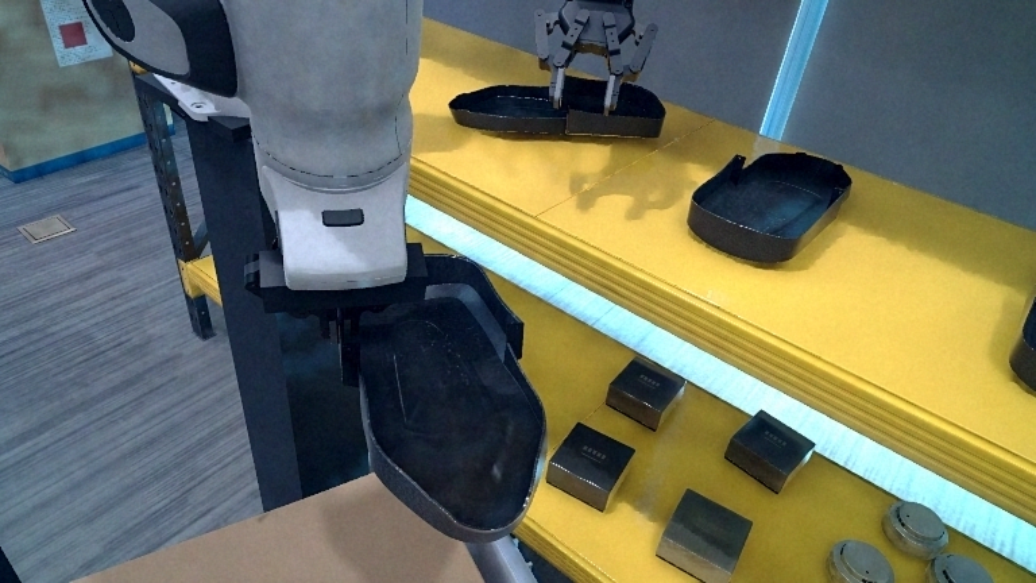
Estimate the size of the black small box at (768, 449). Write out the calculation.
Actual span ≈ 12.0 cm
Opposite edges: (750, 476), (786, 424)
Span in pixels = √((786 - 750)² + (476 - 424)²) = 63 px
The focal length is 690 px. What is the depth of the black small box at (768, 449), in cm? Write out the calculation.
Distance from the camera = focal length × actual span / span in pixels = 690 × 12.0 / 63 = 131.4 cm
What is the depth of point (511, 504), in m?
0.455
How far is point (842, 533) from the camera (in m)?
1.158
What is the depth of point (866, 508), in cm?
120.7
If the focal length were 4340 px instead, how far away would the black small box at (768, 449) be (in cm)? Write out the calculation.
Distance from the camera = focal length × actual span / span in pixels = 4340 × 12.0 / 63 = 826.7 cm
